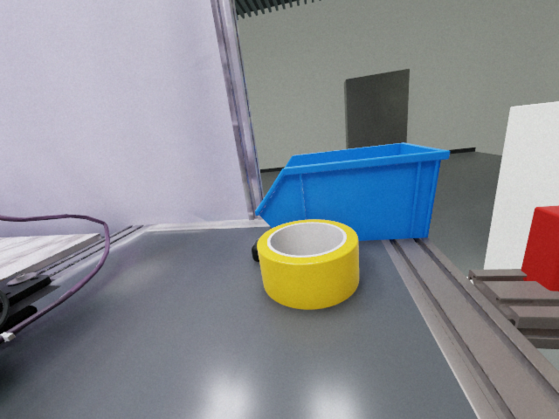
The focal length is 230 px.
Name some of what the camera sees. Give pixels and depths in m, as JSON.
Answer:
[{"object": "blue parts bin", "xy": [389, 206], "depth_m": 0.300}]

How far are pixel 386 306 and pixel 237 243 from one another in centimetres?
23.0

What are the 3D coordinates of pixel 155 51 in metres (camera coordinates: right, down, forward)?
(-0.218, -0.276, 0.411)

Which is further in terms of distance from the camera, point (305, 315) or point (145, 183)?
point (145, 183)

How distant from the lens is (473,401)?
13.1cm

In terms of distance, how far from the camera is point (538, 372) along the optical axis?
142 millimetres

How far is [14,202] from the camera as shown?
22.63 inches

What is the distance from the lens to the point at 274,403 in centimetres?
14.2

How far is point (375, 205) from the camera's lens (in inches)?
11.89

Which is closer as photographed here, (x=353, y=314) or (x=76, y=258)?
(x=353, y=314)

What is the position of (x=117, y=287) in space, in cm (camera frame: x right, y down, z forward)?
(-19.9, 9.6, 28.8)

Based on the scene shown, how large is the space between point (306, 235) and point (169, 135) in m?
0.348

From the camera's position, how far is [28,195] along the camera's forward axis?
559 millimetres

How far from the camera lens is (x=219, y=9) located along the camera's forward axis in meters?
0.359

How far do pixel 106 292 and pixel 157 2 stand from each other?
45.2 centimetres

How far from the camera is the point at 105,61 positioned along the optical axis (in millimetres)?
430

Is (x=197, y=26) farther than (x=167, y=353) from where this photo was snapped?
Yes

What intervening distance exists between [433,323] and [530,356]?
0.052 m
